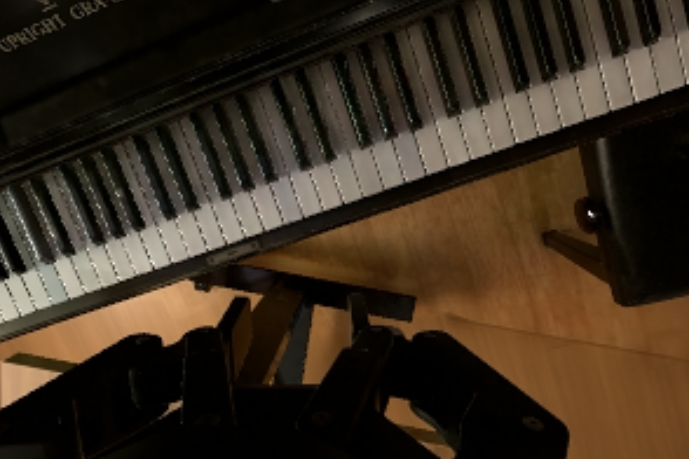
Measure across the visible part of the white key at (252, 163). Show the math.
True span ≈ 14.4 cm
Endpoints: (229, 100), (275, 226)
Span in pixels = √((275 - 229)² + (226 - 100)²) = 134 px
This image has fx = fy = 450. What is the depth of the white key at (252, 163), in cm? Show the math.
Distance = focal length · true span / span in pixels = 450 · 14.4 / 134 = 48.4 cm
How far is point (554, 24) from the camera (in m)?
0.44
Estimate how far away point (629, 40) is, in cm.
42.2
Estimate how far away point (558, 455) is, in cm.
9.8
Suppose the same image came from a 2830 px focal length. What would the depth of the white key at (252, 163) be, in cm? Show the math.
Distance = focal length · true span / span in pixels = 2830 · 14.4 / 134 = 304.1 cm
